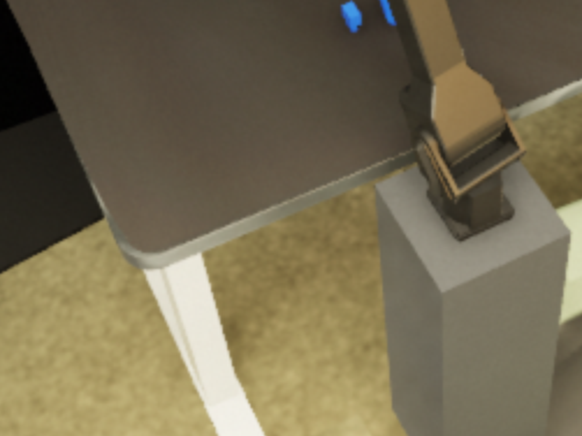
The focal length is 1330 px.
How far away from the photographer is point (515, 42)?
1.390 metres

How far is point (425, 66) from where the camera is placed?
44.99 inches

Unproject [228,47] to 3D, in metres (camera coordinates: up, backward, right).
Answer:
(0.182, -1.424, -0.067)

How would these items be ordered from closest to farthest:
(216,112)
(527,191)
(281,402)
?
(527,191), (216,112), (281,402)

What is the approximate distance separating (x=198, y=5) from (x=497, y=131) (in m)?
0.424

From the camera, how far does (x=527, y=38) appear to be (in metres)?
1.392

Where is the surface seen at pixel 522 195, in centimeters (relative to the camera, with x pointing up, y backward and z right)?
(2.1, -128.2, 22.5)

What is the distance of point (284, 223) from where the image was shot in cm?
230.8

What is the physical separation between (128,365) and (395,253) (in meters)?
0.938

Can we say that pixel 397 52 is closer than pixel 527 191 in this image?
No

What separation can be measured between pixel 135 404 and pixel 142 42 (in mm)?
858

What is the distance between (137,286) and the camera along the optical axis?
7.436 ft

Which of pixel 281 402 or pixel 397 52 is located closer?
pixel 397 52

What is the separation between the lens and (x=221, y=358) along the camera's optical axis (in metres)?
1.993

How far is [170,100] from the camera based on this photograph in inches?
54.70

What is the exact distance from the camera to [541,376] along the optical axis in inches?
58.36

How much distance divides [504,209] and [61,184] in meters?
1.282

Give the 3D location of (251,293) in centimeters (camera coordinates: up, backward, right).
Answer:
(-12.5, -223.6, -6.5)

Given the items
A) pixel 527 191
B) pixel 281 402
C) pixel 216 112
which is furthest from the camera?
pixel 281 402

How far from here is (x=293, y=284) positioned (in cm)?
223.8

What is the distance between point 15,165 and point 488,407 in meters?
1.219

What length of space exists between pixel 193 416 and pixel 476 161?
1.023 m
